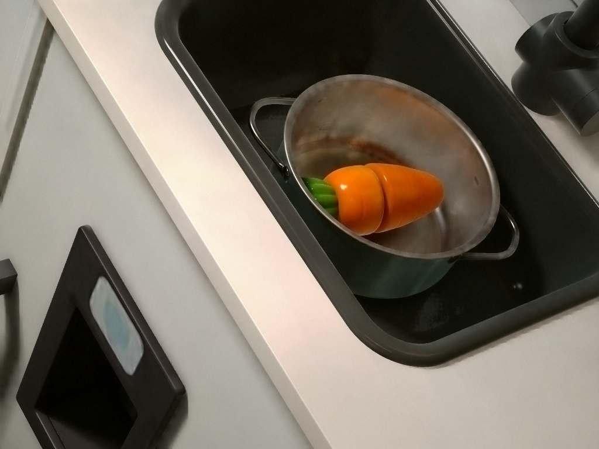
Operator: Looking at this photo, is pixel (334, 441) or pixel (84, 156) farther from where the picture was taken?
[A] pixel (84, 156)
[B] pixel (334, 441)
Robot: [A]
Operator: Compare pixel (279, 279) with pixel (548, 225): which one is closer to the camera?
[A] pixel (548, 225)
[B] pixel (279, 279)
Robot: [B]
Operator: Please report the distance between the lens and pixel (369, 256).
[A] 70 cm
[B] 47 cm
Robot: [A]
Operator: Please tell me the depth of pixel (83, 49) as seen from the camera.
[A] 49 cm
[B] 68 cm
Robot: [B]
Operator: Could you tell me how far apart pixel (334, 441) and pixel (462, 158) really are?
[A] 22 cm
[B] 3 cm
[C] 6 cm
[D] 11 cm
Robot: [A]
